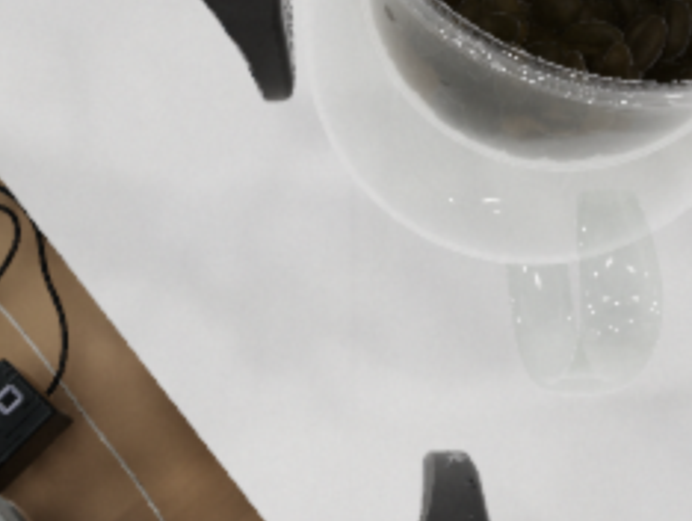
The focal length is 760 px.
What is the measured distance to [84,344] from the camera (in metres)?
1.065

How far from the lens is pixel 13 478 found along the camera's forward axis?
985 mm

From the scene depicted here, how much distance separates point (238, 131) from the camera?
336mm

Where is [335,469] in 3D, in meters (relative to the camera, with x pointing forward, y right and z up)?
(0.283, -0.003, -0.077)

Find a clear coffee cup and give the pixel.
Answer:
(598, 199)

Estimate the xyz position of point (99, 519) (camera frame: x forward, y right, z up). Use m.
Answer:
(0.981, -0.310, -0.326)

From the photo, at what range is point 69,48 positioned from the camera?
0.351 meters

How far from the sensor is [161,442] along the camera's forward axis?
1017 mm

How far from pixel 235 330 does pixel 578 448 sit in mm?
140

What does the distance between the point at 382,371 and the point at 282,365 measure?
3.9 cm

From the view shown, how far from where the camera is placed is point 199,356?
0.978ft

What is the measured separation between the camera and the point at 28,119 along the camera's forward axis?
33.6cm

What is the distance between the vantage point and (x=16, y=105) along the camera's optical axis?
339 mm
